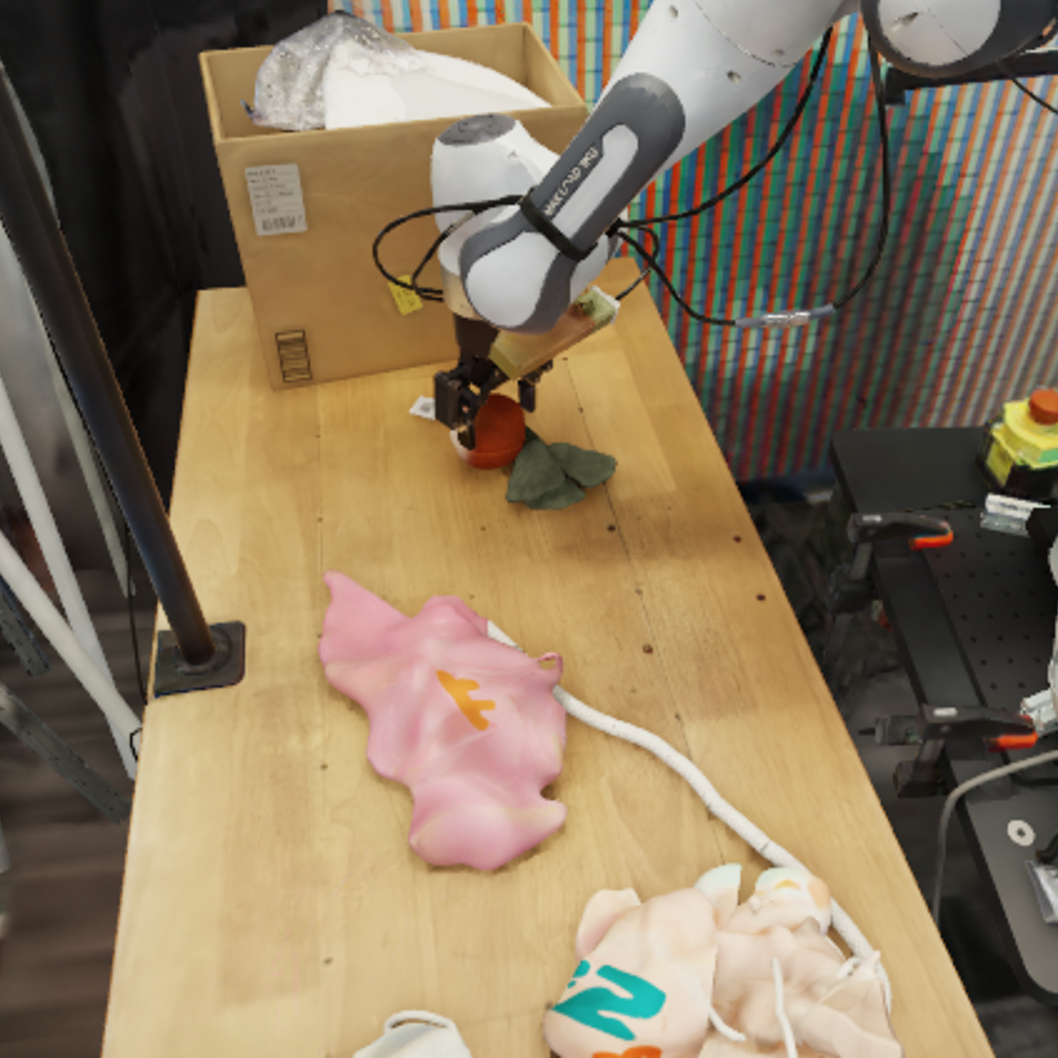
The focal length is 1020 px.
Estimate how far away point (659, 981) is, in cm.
68.5
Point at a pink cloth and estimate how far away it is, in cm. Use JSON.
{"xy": [423, 679], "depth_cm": 85.4}
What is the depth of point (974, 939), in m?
1.631
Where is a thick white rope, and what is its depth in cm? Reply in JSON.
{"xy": [714, 804], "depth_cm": 82.6}
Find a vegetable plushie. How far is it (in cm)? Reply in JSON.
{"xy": [503, 426], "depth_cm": 108.7}
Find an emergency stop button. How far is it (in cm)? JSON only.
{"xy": [1039, 423], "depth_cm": 106.0}
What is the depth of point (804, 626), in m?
1.976
